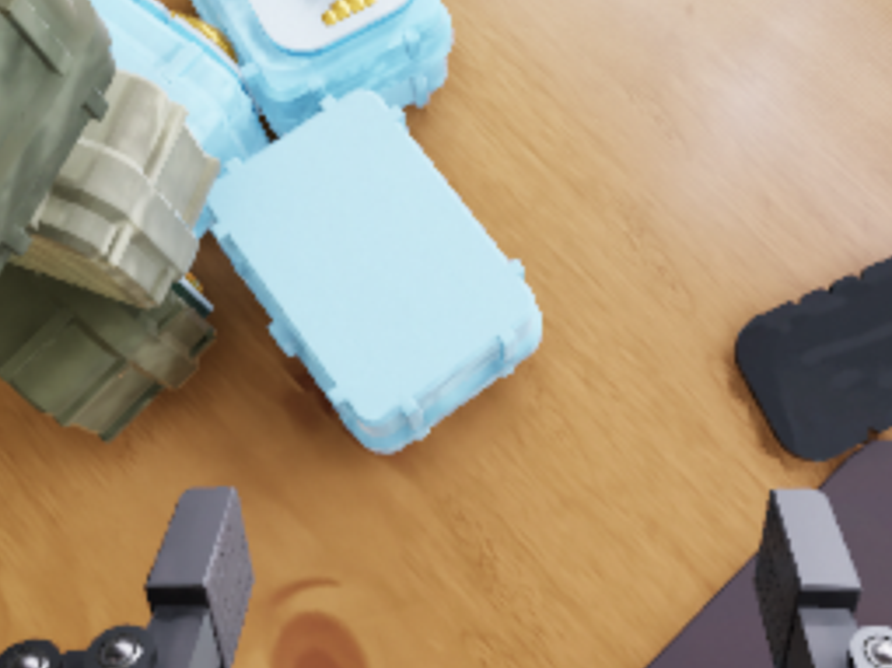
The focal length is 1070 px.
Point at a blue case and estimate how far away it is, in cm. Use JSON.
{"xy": [337, 211], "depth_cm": 31.7}
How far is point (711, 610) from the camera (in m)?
0.335
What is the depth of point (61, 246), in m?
0.245
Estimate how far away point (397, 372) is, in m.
0.303
